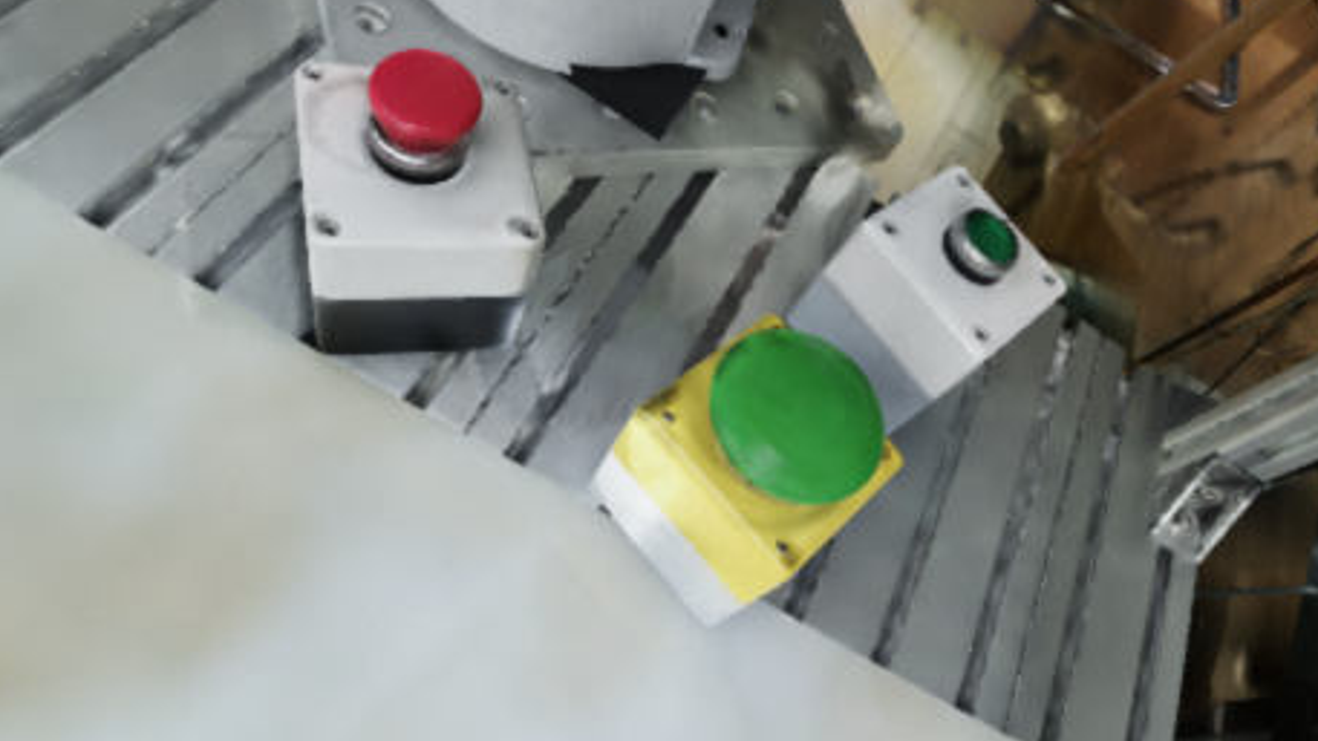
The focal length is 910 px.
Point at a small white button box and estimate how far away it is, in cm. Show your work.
Location: (915, 260)
Edge pixels: (859, 227), (980, 363)
Apparent size = √((980 − 859)² + (363 − 227)²) = 182 px
True size ≈ 6.9 cm
Depth = focal length × true size ÷ apparent size = 910 × 6.9 ÷ 182 = 34.5 cm
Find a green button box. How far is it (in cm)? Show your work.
Location: (788, 402)
Edge pixels: (680, 377), (823, 544)
Apparent size = √((823 − 680)² + (544 − 377)²) = 220 px
True size ≈ 7.0 cm
Depth = focal length × true size ÷ apparent size = 910 × 7.0 ÷ 220 = 29.0 cm
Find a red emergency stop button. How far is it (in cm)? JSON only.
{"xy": [431, 148], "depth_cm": 27.1}
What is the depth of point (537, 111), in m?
0.379
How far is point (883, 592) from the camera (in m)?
0.367
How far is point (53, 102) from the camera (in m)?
0.329
